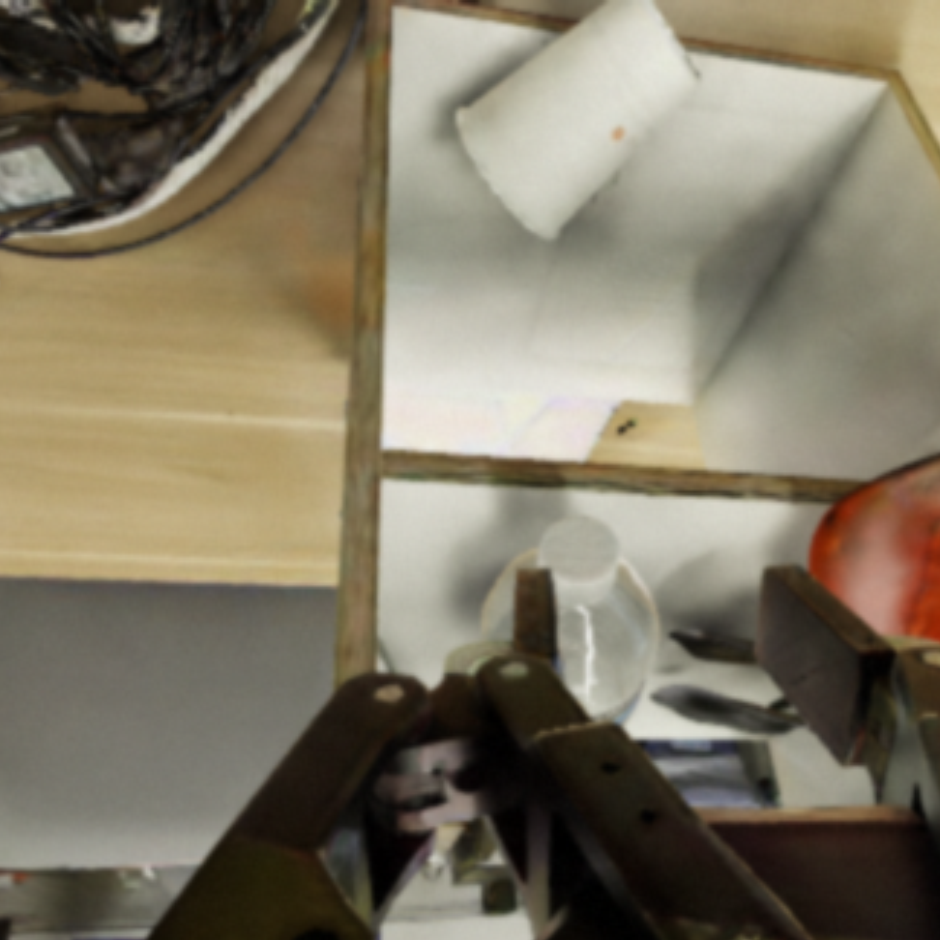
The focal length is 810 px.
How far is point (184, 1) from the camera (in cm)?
41.5
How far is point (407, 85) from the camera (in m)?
0.46
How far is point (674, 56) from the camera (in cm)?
39.5
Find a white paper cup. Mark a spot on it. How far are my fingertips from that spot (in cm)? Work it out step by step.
Where the fingertips would meet: at (653, 604), depth ≈ 16.9 cm
White paper cup: at (619, 47), depth ≈ 39.6 cm
Forward = object depth − fingertip depth = 39.6 − 16.9 = 22.7 cm
Right of the fingertips ≈ 3.3 cm
Down from the fingertips ≈ -24.8 cm
Distance = √(forward² + right² + down²) = √(22.7² + 3.3² + (-24.8)²) = 33.8 cm
